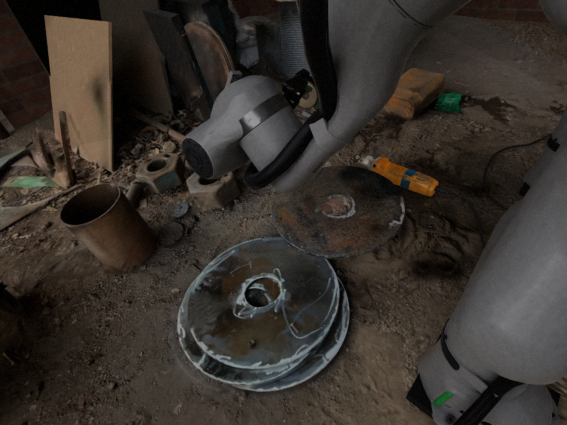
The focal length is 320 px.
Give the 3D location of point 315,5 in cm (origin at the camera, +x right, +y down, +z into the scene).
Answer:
(2.3, -14.8, 22.7)

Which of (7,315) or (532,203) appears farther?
(7,315)

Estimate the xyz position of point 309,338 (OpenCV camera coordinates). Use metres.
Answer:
(0.056, 0.267, 0.670)

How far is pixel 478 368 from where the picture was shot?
458 mm

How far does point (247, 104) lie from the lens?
0.43 m

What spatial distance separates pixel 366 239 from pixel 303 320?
10.14 inches

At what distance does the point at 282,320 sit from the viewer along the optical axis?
0.71m

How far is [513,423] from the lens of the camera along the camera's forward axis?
1.588 ft

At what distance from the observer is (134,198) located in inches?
44.71

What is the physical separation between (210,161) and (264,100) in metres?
0.12

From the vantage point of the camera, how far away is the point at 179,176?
3.858 ft

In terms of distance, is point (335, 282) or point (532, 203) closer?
point (532, 203)

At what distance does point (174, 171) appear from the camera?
115.0cm

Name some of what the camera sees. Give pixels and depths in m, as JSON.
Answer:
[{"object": "rusty metal disc", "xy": [367, 216], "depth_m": 0.857}, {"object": "rusty steel pipe", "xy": [116, 248], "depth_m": 0.861}, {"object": "ground disc", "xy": [209, 369], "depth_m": 0.658}, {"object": "yellow angle grinder", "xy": [384, 169], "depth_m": 1.056}]

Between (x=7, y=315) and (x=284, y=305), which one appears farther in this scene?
(x=7, y=315)

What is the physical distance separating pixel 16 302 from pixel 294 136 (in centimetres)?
98.4

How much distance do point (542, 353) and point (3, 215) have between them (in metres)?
1.67

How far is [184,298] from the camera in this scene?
804mm
